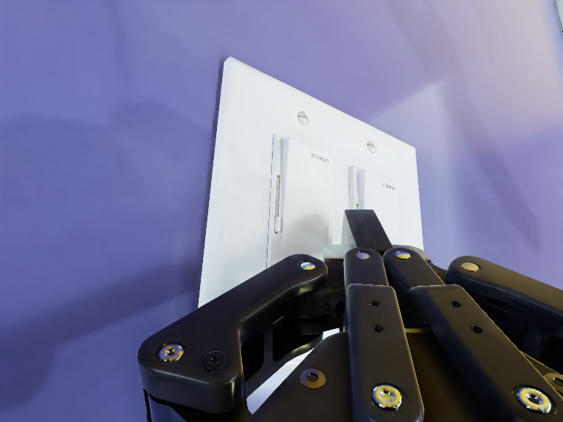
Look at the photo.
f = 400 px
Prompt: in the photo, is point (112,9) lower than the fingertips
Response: nope

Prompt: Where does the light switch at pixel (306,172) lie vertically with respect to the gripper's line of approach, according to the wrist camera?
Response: up: 0.8 inches

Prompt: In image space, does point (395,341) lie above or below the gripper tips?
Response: below

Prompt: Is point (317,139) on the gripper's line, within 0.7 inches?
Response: nope

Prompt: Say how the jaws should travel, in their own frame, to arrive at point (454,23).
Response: right: 4.3 inches / up: 3.4 inches / forward: 8.5 inches

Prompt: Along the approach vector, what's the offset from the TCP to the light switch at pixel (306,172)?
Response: 0.5 inches

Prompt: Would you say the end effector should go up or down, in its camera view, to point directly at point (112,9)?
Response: up

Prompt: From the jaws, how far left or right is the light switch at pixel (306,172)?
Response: left: 0.8 inches

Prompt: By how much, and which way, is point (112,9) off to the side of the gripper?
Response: left: 3.7 inches

